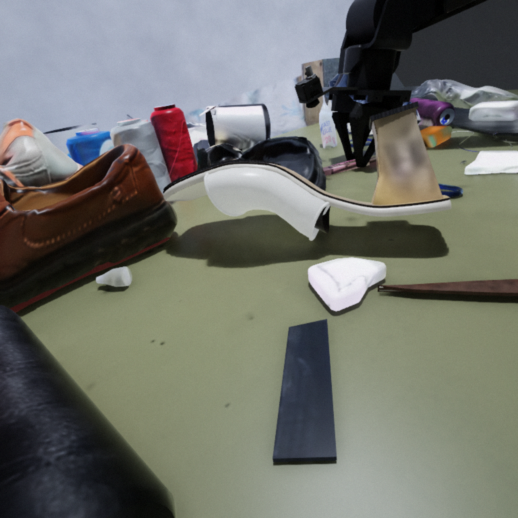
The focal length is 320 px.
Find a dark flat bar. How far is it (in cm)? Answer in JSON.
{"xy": [296, 442], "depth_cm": 13.8}
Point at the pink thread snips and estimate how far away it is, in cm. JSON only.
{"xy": [341, 168], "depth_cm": 46.6}
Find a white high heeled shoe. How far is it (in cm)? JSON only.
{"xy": [238, 179], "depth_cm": 24.8}
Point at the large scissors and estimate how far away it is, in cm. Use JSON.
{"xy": [503, 284], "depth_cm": 20.0}
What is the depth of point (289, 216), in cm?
26.0
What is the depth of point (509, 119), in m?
0.566
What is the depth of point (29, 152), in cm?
33.1
